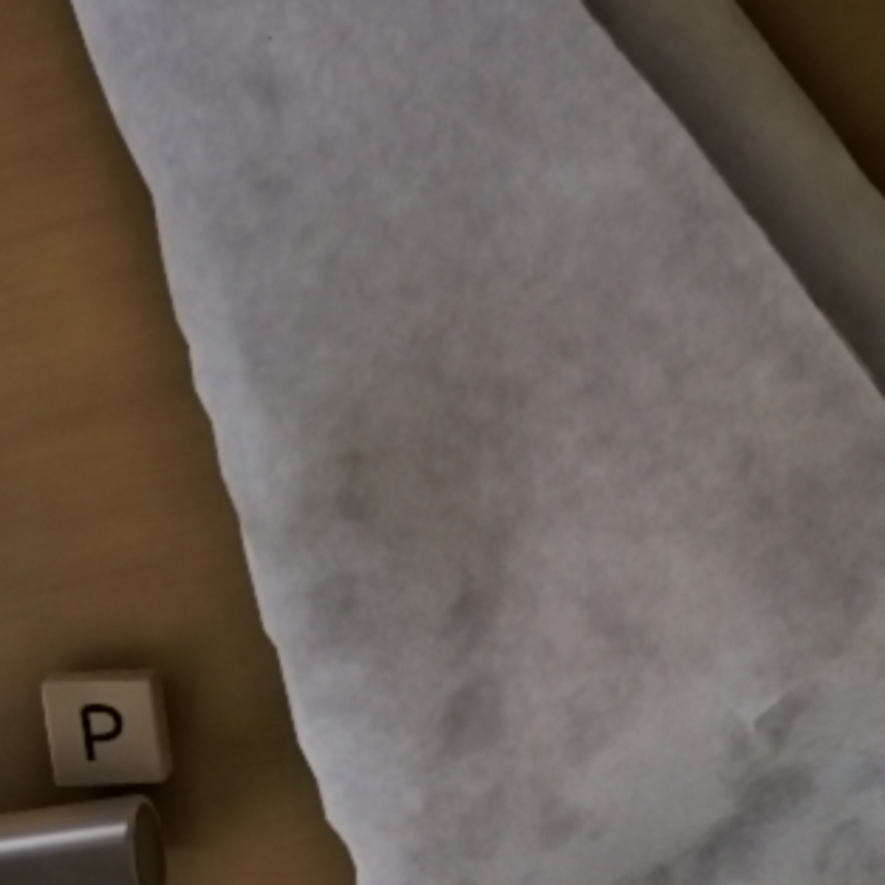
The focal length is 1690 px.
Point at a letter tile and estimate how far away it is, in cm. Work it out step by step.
Pixel: (94, 708)
Edge pixels: (48, 731), (166, 724)
Apparent size = sqrt((166 - 48)^2 + (731 - 724)^2) = 118 px
True size ≈ 2.0 cm
Distance = focal length * true size / apparent size = 1690 * 2.0 / 118 = 28.6 cm
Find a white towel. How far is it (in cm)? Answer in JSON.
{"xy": [606, 657], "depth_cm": 25.3}
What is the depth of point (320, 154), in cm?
24.4
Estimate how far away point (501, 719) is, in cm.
26.0
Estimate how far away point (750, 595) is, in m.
0.249
